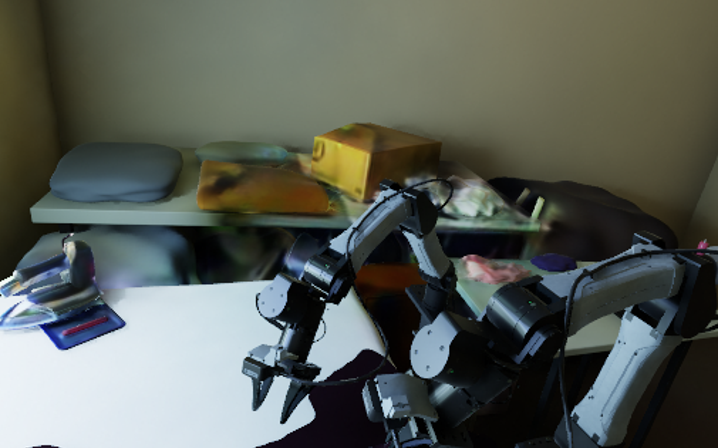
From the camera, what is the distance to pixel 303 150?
2474 mm

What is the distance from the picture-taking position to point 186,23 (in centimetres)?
211.2

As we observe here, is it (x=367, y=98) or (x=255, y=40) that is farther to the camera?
(x=367, y=98)

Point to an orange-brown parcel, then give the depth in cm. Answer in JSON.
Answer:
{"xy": [245, 189], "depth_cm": 173.2}

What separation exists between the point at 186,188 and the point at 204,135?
2.051 ft

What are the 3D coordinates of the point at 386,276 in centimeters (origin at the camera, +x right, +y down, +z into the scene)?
(10.1, 19.3, 169.6)

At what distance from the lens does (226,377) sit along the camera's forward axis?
0.939 m

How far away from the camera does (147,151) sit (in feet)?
6.124

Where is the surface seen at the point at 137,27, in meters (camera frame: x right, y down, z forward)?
(-1.005, -0.892, 2.079)

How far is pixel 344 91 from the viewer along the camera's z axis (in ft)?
7.844

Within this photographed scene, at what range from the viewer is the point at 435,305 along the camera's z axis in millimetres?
1189

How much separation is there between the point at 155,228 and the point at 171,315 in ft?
2.376

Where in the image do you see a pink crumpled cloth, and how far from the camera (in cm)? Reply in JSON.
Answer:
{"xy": [477, 263], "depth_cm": 161.0}

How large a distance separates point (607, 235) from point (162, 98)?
7.293 ft

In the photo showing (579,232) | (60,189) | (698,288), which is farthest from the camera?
(579,232)

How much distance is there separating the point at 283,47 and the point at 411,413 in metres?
2.079

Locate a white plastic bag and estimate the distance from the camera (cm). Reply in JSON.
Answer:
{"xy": [459, 204], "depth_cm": 190.8}

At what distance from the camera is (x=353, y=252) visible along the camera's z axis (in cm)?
80.5

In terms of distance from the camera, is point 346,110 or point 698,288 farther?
point 346,110

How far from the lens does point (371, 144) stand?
1923 mm
